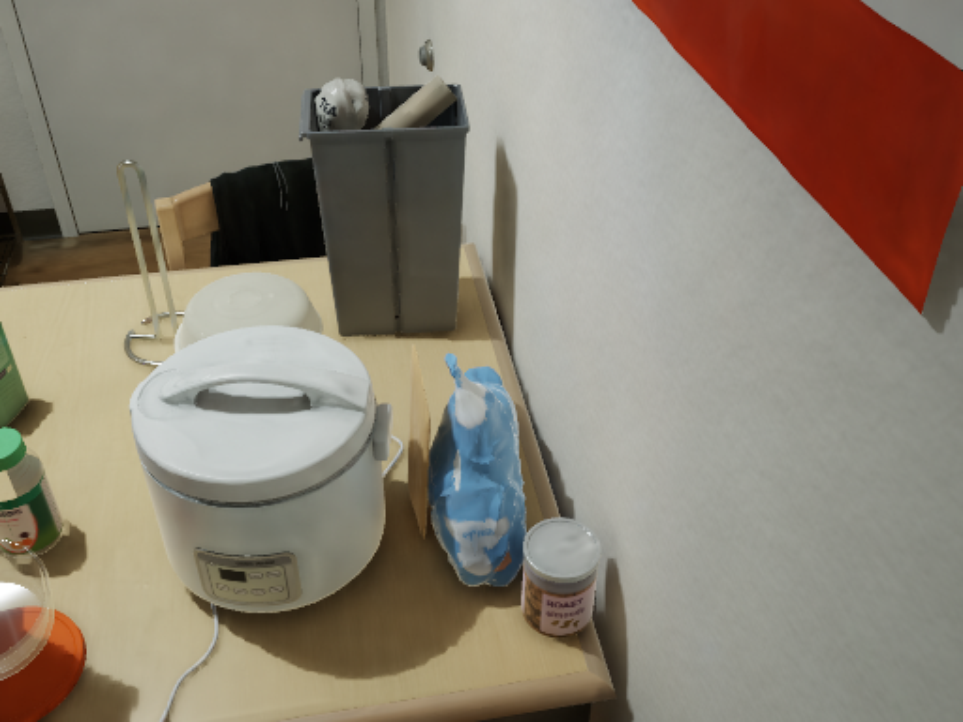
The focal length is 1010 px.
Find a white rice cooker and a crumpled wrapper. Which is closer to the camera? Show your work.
White rice cooker: at (264, 527), depth ~ 104.9 cm
Crumpled wrapper: at (337, 106), depth ~ 139.0 cm
Comparison: 104.9 < 139.0
Closer to the camera: white rice cooker
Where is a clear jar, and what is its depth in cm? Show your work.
Location: (563, 615)
Edge pixels: (521, 597), (594, 604)
Size in pixels = sqrt((594 - 521)**2 + (604 - 597)**2) = 73 px
True size ~ 8.2 cm
Distance from the camera = focal length * true size / size in pixels = 1010 * 8.2 / 73 = 113.5 cm
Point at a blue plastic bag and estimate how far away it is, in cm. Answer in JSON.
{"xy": [469, 470], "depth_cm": 116.4}
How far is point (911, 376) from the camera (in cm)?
51.6
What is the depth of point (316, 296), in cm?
166.1
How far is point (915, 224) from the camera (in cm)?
48.1
